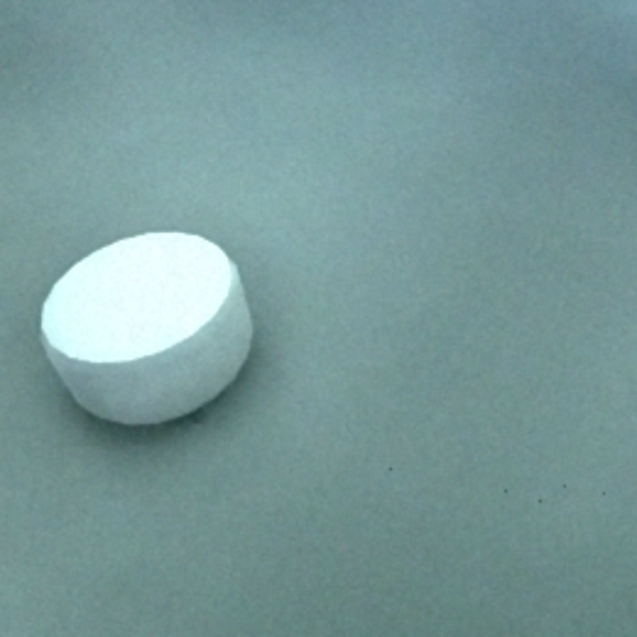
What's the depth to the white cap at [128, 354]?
It's roughly 2.8 in from the lens.
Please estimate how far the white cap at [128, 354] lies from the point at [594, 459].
Around 2.1 in, point to point.
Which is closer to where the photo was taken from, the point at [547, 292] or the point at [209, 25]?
The point at [547, 292] sits closer.
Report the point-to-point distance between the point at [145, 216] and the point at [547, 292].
roughly 2.7 in
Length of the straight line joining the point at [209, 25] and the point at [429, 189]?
Around 3.6 in, point to point.
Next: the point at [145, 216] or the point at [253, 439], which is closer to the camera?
The point at [253, 439] sits closer.
